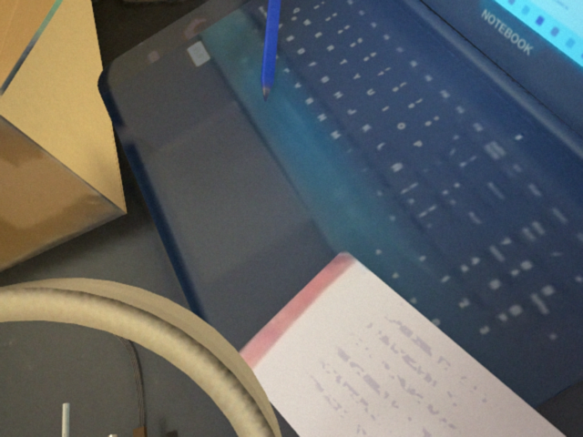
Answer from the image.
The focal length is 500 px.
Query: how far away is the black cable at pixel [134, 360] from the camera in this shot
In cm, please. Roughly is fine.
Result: 33 centimetres
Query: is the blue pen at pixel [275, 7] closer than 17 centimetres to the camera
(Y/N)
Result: N
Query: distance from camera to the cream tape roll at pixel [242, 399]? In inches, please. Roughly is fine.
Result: 3 inches
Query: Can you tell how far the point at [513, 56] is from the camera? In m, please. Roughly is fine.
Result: 0.31 metres
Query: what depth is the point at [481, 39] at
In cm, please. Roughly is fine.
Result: 33 centimetres
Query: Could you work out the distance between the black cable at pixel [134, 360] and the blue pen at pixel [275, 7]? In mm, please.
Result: 276 millimetres
